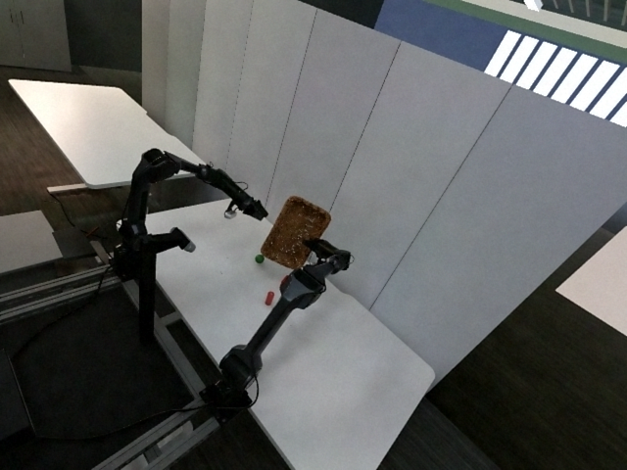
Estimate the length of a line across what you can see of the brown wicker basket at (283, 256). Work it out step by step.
True span ≈ 29.2 cm
Opposite edges: (279, 264), (312, 203)
Span in the image = sqrt((312 - 279)^2 + (264 - 203)^2) = 69 px
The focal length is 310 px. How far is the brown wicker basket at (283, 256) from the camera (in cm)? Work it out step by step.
Distance = focal length * true span / span in the image = 310 * 29.2 / 69 = 131.2 cm
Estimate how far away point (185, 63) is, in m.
1.946
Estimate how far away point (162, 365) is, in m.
0.940
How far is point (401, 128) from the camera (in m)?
1.138
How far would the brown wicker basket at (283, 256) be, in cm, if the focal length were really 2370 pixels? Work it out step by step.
Distance = focal length * true span / span in the image = 2370 * 29.2 / 69 = 1003.0 cm
